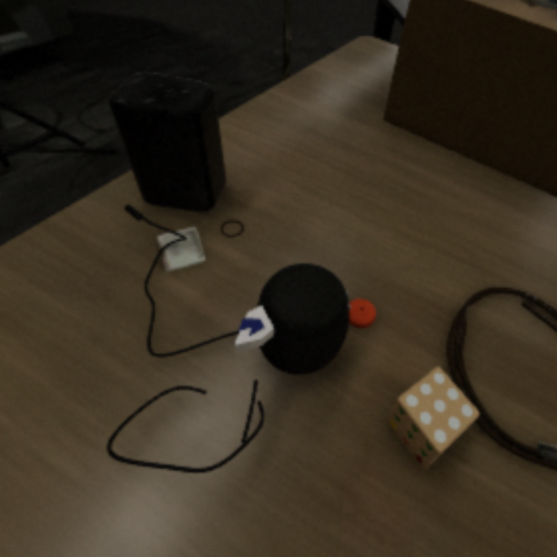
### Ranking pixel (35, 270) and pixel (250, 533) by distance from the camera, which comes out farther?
I think pixel (35, 270).

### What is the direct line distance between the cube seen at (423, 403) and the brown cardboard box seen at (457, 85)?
Just about 53.4cm.

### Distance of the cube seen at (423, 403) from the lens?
Close to 38.1cm.

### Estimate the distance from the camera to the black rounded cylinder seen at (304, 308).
Looks like 38.8cm.

